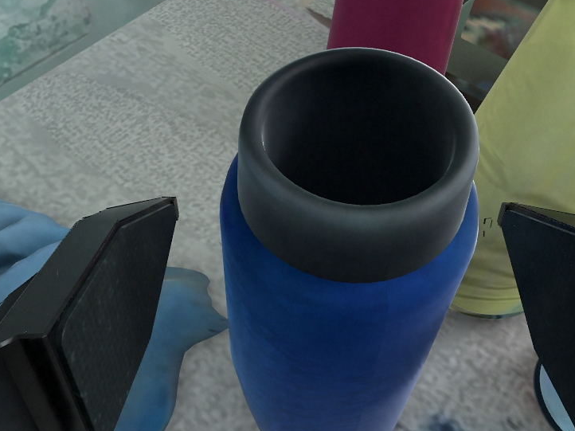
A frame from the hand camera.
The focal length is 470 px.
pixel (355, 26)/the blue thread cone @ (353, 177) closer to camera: blue thread cone @ (353, 177)
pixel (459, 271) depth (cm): 7.5
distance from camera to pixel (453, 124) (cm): 6.8
